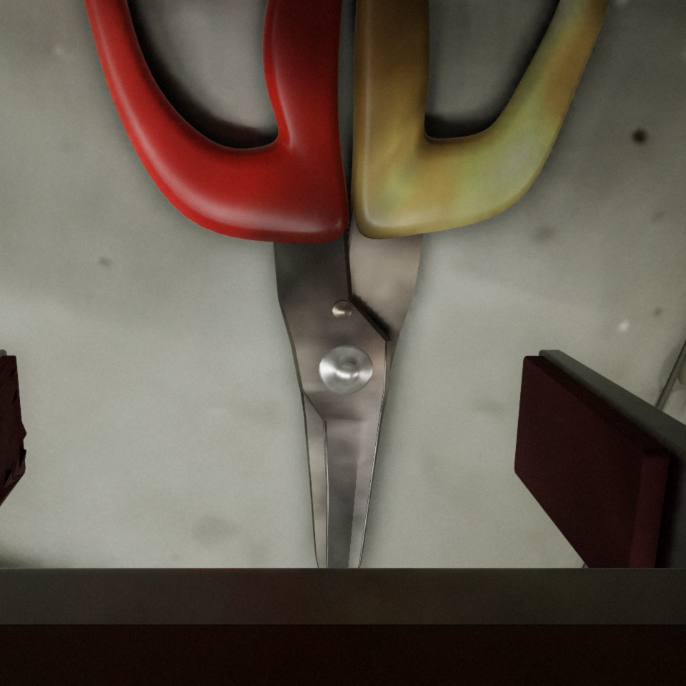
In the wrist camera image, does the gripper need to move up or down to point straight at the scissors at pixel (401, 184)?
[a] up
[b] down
a
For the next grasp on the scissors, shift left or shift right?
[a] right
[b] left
a
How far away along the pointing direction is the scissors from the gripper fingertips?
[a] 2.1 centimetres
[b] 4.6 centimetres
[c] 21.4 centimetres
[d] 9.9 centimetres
a
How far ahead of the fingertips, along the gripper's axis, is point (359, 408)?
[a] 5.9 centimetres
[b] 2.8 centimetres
b
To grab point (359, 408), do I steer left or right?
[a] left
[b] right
b
